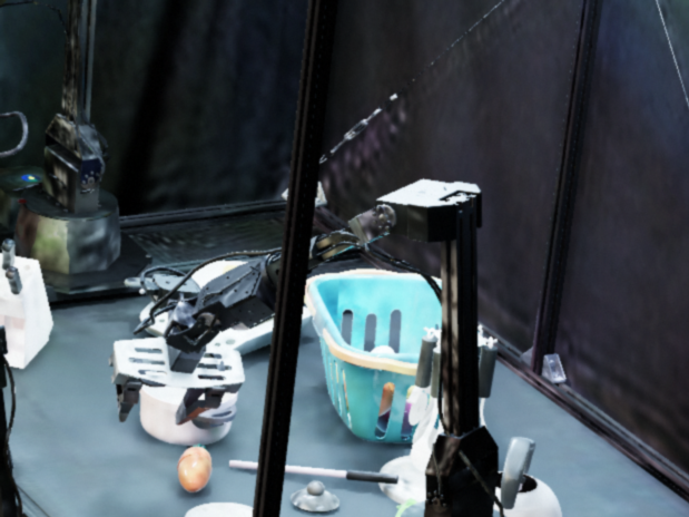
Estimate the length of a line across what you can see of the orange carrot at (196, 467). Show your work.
Actual size: about 3.8 cm
Endpoints: (177, 467), (211, 467)
Size in pixels = 211 - 177 = 34 px
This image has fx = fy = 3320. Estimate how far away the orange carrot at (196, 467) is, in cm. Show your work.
Depth = focal length * actual size / size in pixels = 3320 * 3.8 / 34 = 371.1 cm
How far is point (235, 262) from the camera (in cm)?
422.6
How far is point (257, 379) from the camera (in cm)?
406.4
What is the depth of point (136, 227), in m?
4.448
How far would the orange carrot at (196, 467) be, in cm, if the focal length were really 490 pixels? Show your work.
Depth = focal length * actual size / size in pixels = 490 * 3.8 / 34 = 54.8 cm
